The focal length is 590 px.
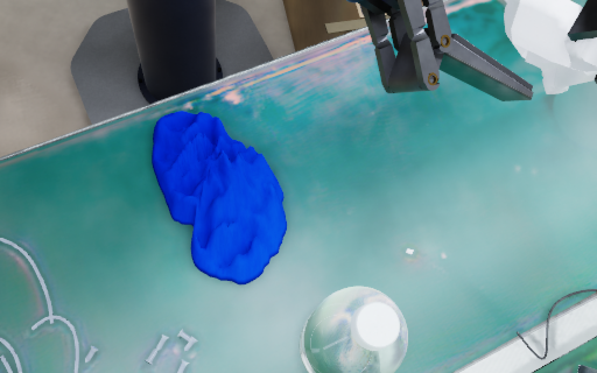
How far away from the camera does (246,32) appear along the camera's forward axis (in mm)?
1571

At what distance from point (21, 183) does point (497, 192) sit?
53.2 cm

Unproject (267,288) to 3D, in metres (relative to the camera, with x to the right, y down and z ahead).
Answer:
(-0.033, 0.108, 0.617)

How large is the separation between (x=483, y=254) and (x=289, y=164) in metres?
0.241

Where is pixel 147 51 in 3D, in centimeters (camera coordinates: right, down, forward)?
(-32.3, -28.8, 125.2)

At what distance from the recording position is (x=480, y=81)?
1.008ft

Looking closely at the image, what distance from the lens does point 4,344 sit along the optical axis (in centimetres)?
56.4

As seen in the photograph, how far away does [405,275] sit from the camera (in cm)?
64.1

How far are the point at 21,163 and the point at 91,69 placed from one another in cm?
91.8

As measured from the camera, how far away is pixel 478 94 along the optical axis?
0.731 metres

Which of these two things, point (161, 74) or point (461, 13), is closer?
point (461, 13)

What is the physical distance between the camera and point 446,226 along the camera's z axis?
66.6cm

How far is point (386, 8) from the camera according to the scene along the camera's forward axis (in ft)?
0.922

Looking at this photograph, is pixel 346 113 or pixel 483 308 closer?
pixel 483 308

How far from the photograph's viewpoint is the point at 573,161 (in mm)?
716

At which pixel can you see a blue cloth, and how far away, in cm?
[230,217], 61.6 cm

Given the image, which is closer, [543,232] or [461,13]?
[543,232]

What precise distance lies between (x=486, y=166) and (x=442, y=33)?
0.456 m
